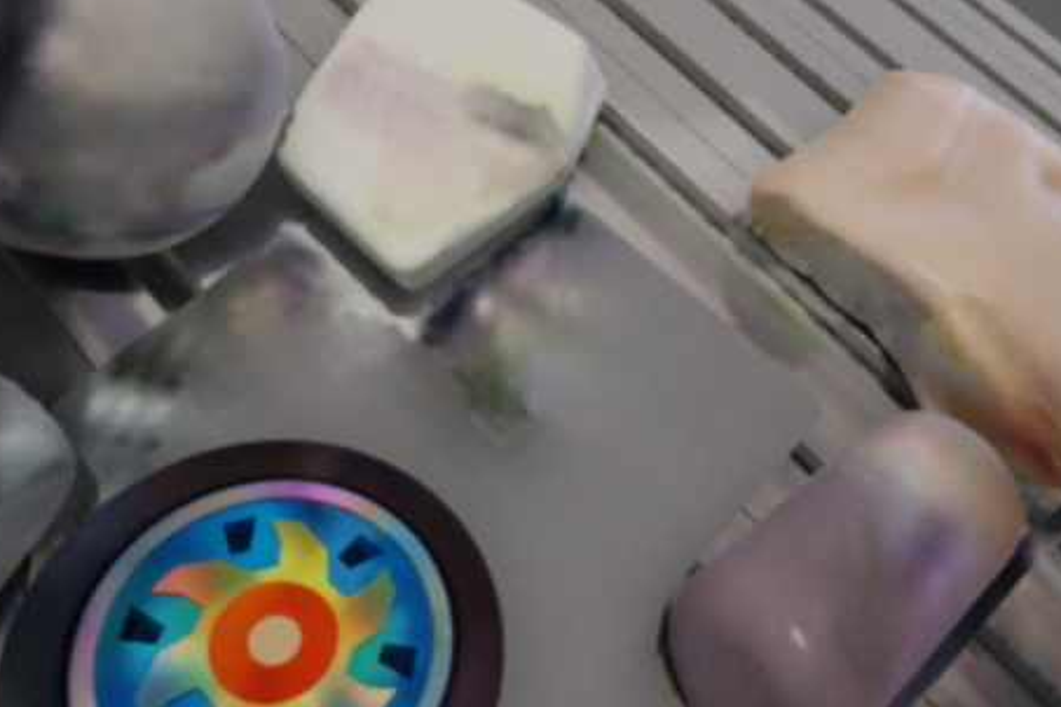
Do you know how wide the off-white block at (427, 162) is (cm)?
6.0
